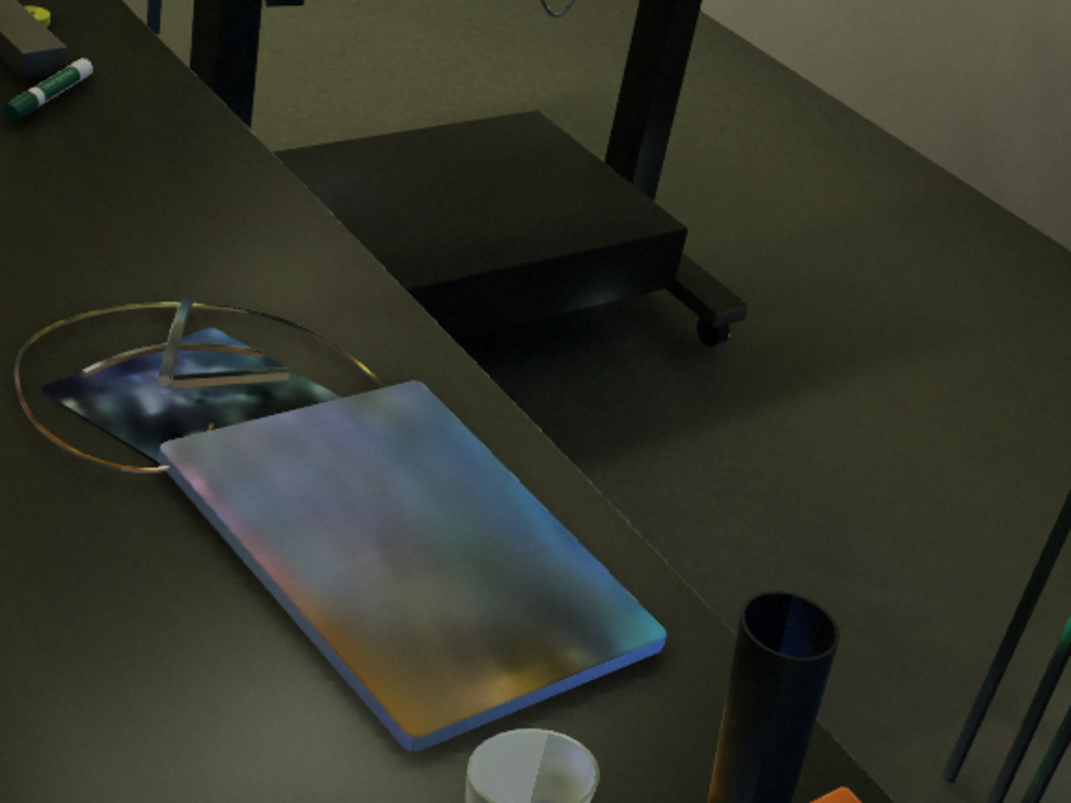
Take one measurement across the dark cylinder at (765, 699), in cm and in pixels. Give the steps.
Real span ≈ 4.7 cm
Edges: (726, 693), (819, 709)
Apparent span = sqrt((819 - 726)^2 + (709 - 693)^2) = 94 px
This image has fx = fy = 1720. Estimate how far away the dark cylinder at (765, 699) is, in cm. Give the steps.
Distance from the camera = focal length * real span / apparent span = 1720 * 4.7 / 94 = 86.0 cm
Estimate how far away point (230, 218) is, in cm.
147.3
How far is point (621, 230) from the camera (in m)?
2.646
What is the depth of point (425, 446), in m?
1.219
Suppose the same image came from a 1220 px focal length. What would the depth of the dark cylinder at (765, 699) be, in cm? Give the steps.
Distance from the camera = focal length * real span / apparent span = 1220 * 4.7 / 94 = 61.0 cm
